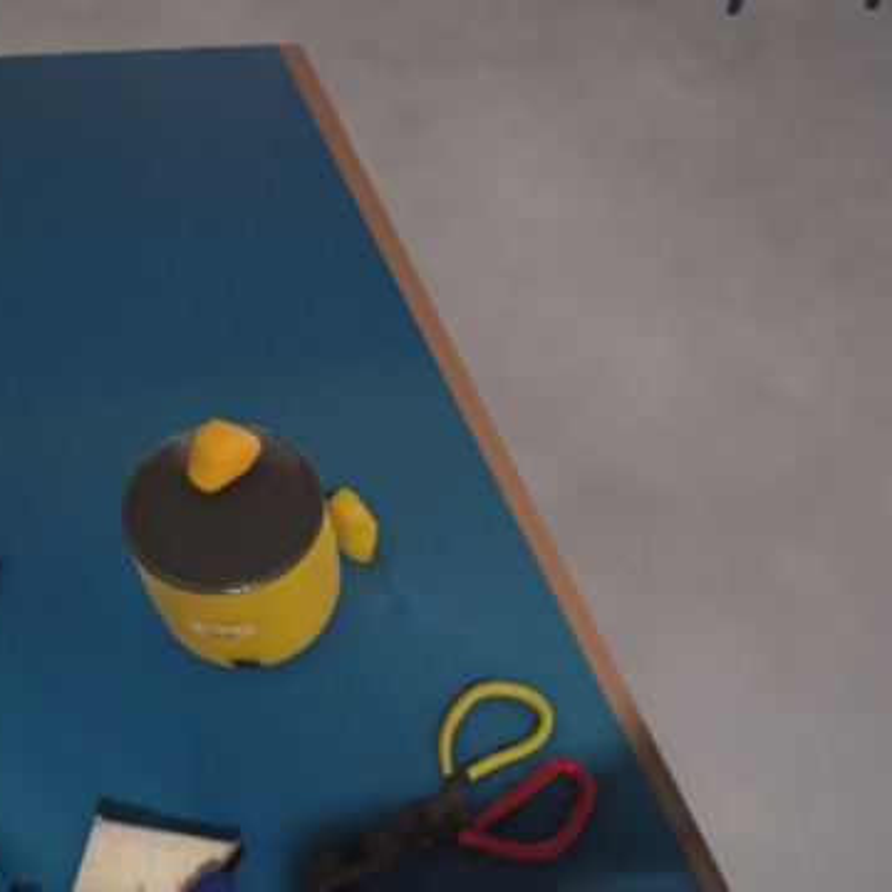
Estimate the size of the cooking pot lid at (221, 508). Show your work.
Physical size: about 12.6 cm
Edges: (161, 569), (284, 446)
Apparent size = sqrt((284 - 161)^2 + (569 - 446)^2) = 174 px
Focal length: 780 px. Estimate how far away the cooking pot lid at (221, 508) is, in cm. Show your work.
Depth = focal length * physical size / apparent size = 780 * 12.6 / 174 = 56.5 cm
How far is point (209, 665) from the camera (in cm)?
60.7
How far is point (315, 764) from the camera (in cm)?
57.2
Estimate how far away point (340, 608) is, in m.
0.646
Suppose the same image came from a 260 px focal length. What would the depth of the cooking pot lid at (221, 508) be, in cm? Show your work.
Depth = focal length * physical size / apparent size = 260 * 12.6 / 174 = 18.8 cm
